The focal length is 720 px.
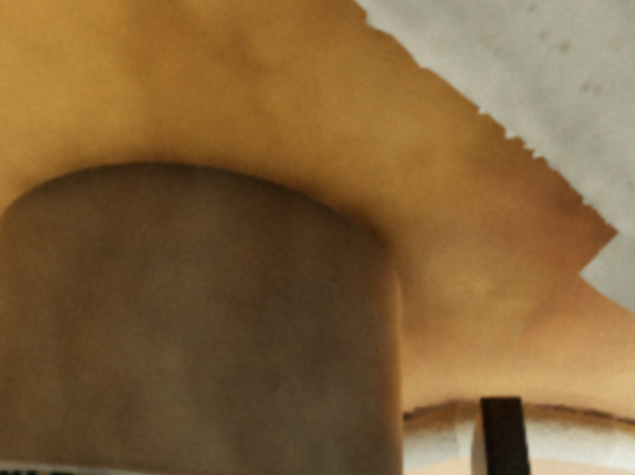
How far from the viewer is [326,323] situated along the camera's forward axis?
10.5cm

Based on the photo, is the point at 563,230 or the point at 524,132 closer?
the point at 524,132

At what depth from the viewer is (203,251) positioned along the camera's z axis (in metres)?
0.10

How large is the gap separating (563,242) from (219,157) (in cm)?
6.2

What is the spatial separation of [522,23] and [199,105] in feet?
0.17

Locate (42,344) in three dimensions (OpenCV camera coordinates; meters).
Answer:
(-0.038, 0.015, 0.093)

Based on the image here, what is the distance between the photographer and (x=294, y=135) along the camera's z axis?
10.4cm

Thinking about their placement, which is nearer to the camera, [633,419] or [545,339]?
[545,339]

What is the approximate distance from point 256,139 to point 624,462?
157 millimetres

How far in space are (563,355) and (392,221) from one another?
7.0 cm

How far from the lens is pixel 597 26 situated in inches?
2.47

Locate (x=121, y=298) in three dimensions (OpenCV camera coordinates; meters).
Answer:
(-0.027, 0.008, 0.095)

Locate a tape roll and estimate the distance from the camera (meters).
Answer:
[183,414], 0.088 meters

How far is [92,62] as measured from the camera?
0.09 metres

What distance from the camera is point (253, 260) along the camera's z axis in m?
0.10

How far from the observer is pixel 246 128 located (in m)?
0.10

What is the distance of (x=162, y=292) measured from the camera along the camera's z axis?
3.79 inches

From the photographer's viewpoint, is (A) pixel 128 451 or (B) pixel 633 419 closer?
(A) pixel 128 451
